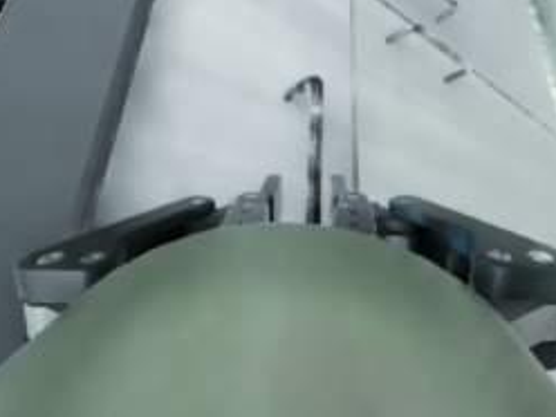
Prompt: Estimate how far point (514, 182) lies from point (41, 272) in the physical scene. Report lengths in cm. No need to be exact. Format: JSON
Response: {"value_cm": 46}

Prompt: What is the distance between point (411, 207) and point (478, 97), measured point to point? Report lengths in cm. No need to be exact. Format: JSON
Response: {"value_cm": 36}

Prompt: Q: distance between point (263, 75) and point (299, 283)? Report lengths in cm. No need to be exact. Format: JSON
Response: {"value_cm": 20}

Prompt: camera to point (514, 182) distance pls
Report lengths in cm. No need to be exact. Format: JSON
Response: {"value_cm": 39}

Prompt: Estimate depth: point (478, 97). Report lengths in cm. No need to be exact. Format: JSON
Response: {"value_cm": 37}

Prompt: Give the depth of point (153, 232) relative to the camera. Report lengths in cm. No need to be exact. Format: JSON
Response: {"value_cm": 11}

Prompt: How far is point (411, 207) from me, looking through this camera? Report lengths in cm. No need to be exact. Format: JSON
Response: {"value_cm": 11}

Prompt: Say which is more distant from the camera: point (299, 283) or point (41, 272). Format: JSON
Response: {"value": "point (41, 272)"}

